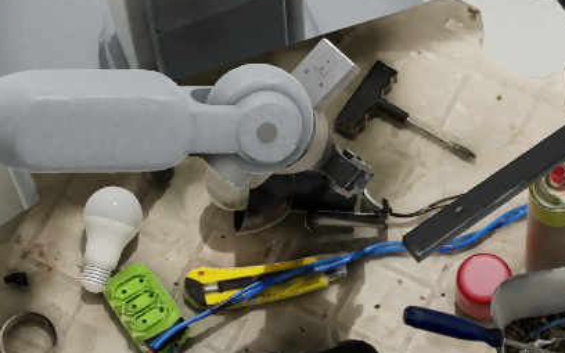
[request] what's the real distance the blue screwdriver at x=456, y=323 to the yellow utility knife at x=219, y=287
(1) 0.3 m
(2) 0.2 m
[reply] 1
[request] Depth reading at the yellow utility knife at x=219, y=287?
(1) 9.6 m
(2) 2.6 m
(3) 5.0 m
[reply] 2
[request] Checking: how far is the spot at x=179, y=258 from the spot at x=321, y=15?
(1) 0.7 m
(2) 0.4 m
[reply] 1
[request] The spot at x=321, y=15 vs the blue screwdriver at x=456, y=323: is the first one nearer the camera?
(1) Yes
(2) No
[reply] 2
